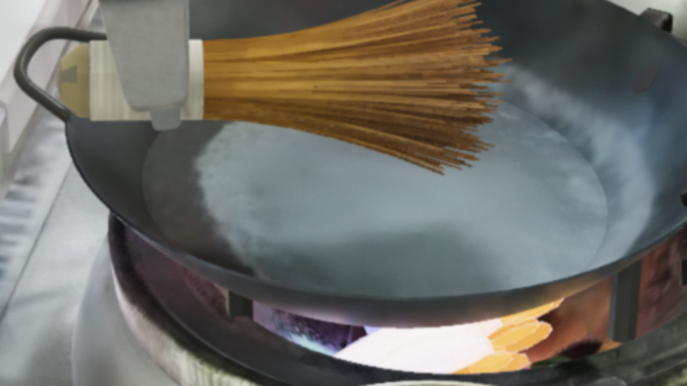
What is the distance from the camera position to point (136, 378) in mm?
1575

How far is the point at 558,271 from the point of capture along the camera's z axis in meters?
1.59

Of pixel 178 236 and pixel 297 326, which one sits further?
pixel 297 326

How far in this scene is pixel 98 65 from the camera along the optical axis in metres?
1.50

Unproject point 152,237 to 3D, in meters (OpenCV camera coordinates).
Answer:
(-0.116, 0.027, 1.484)

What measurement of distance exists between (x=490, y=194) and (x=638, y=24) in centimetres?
17.9

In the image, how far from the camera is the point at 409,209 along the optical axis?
64.32 inches

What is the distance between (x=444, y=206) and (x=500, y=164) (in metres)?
0.07

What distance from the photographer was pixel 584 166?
1.70 m

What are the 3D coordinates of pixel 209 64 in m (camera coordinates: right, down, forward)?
(-0.083, -0.079, 1.512)

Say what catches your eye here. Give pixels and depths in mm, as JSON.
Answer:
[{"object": "bamboo wok brush", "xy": [413, 80], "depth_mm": 1503}]

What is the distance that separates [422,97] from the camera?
1519 mm

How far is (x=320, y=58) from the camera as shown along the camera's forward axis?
59.76 inches

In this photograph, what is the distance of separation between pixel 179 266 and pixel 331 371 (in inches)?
6.09

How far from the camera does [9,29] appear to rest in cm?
190.4

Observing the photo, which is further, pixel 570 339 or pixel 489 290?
pixel 570 339

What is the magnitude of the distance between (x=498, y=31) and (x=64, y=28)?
32.2 centimetres
